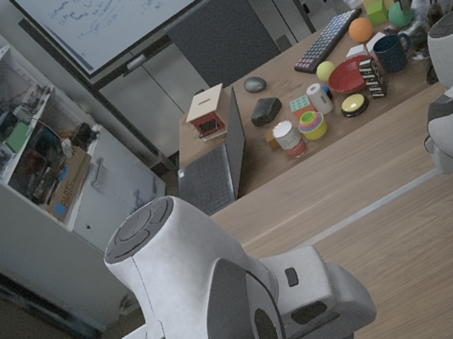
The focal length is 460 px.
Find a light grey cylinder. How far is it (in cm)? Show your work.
Location: (325, 107)
Opposite edges: (311, 85), (328, 112)
Size in the image = √((328 − 311)² + (112 − 85)²) = 32 px
True size ≈ 10.1 cm
Distance = focal length × true size ÷ size in the image = 460 × 10.1 ÷ 32 = 145.2 cm
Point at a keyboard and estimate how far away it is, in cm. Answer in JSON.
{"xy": [314, 56], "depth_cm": 164.4}
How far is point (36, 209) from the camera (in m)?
2.092
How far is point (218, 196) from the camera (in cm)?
142.9
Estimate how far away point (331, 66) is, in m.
1.493
